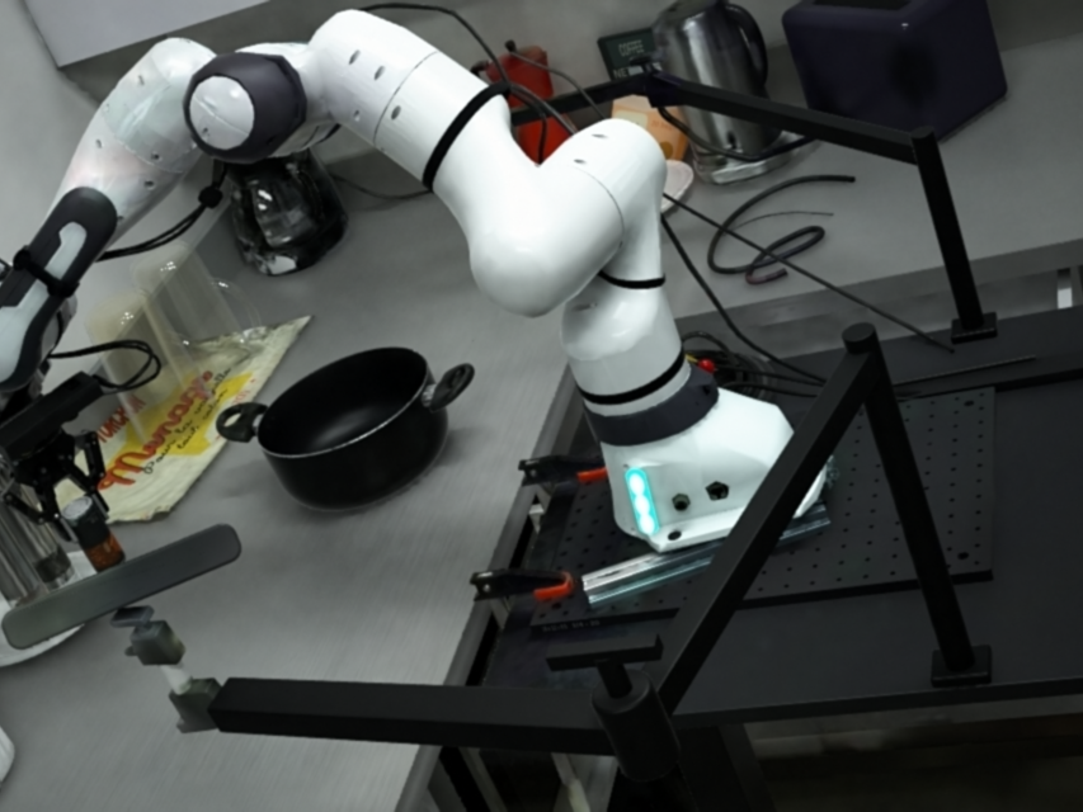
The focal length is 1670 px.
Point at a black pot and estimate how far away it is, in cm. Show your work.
Position in the image: (356, 426)
Edge pixels: (271, 468), (472, 379)
Size in the image = √((472 − 271)² + (468 − 379)²) = 220 px
Physical size ≈ 28.4 cm
Depth = focal length × physical size / size in the image = 1670 × 28.4 / 220 = 215.6 cm
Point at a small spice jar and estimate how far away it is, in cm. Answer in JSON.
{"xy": [107, 557], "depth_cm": 196.4}
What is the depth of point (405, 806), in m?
1.637
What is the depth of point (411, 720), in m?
1.094
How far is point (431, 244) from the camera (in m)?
2.769
